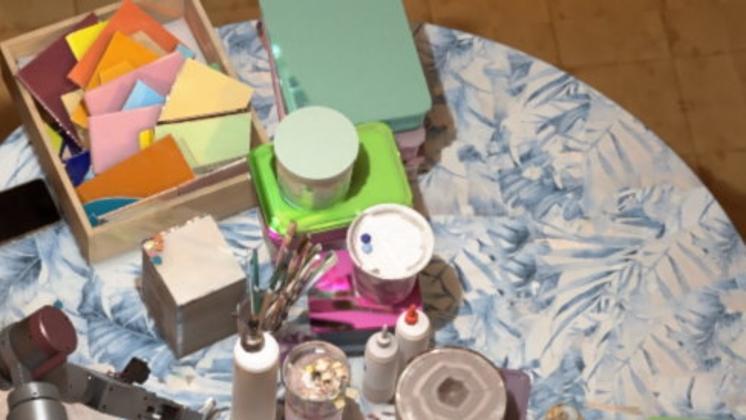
lens-to-green lidded tub at column 322, row 175 distance: 376 centimetres.
the green lidded tub at column 322, row 175 width estimate: 10 centimetres.
range the white glue bottle at column 261, row 367 to the maroon tile at column 51, row 71: 59 centimetres.
est. distance the pale yellow-orange tile at column 193, row 98 to the green lidded tub at column 322, row 175: 29 centimetres.
